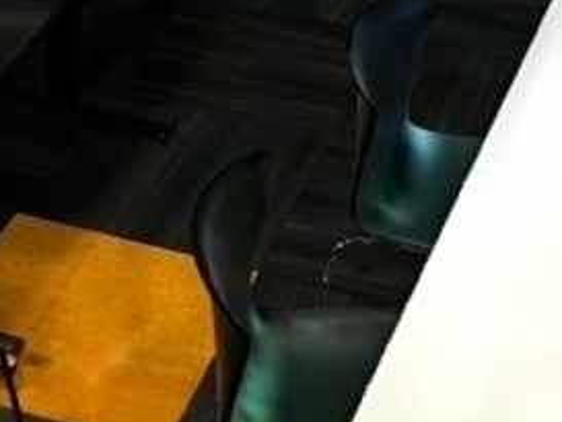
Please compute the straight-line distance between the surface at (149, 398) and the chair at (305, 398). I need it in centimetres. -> 66
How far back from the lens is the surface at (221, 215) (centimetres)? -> 244
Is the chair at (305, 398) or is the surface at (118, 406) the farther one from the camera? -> surface at (118, 406)
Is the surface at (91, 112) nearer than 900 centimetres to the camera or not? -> yep
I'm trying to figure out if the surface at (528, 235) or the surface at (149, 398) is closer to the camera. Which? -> surface at (528, 235)
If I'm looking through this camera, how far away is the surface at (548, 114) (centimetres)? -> 281
